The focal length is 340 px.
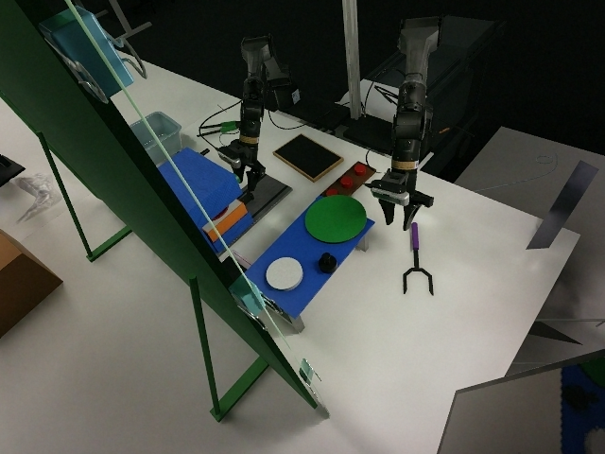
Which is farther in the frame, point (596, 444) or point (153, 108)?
point (153, 108)

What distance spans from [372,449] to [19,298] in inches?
40.03

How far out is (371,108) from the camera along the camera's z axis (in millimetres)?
1357

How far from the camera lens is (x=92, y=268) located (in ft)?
3.52

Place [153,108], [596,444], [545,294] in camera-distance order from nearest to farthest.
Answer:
[596,444]
[545,294]
[153,108]

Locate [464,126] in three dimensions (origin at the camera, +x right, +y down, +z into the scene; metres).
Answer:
(0.922, -0.572, 1.939)

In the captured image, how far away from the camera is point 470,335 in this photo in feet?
2.48

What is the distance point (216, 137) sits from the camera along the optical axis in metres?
1.40

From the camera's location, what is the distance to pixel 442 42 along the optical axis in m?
1.50

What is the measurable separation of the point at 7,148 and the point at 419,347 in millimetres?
2024

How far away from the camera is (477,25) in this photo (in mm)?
1541

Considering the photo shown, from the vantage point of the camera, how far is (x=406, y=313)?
809 mm

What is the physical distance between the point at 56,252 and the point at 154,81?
3.609ft

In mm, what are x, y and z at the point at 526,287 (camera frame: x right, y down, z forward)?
(524, 141, 799)

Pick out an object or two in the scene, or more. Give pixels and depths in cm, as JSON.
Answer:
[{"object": "blue table", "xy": [295, 261], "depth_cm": 79.6}, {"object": "black knobbed cylinder", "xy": [325, 260], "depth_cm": 75.0}, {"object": "black rectangular board", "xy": [307, 157], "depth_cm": 120.2}, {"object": "fork", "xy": [422, 270], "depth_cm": 86.7}, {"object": "disc", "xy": [344, 218], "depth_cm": 85.7}]

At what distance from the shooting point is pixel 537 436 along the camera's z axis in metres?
0.28

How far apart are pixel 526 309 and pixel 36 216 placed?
1.61 metres

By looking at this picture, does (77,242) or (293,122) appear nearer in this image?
(77,242)
